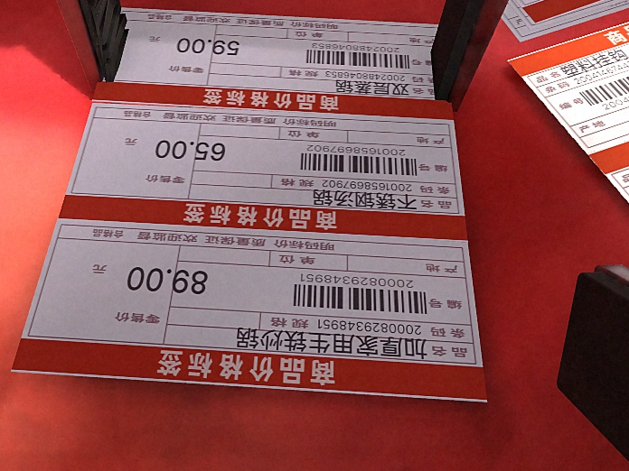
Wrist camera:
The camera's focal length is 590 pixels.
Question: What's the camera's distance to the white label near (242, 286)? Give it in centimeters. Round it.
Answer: 13

